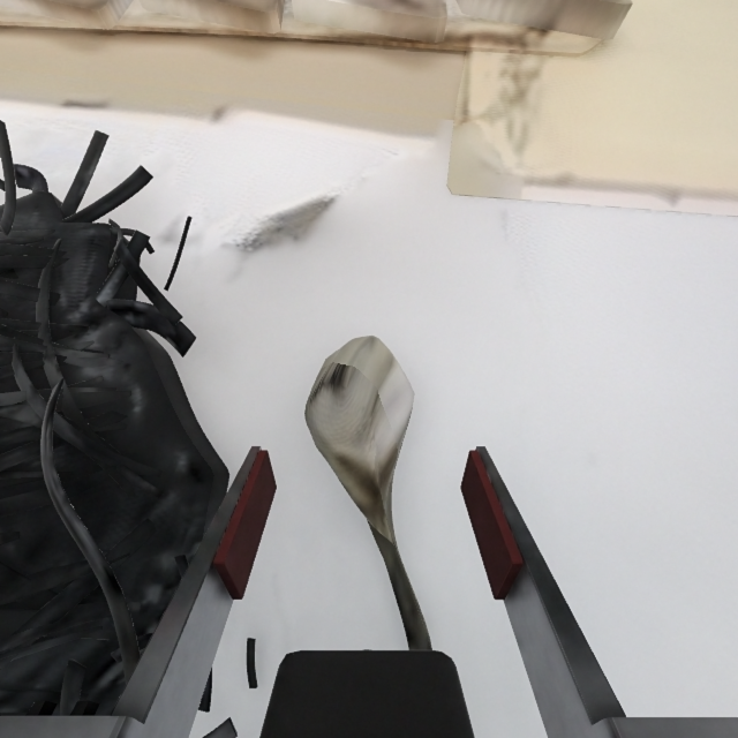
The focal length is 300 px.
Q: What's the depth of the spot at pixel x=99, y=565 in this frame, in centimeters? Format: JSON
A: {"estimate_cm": 10.9}
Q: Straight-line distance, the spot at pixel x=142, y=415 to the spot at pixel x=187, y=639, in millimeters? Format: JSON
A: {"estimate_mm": 114}
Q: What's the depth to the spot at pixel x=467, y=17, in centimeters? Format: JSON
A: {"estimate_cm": 31.1}
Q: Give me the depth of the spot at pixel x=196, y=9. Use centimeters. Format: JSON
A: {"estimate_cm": 29.8}
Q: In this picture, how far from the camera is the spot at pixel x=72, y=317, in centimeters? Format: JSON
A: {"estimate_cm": 16.4}
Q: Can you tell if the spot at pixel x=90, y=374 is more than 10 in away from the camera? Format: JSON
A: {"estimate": false}
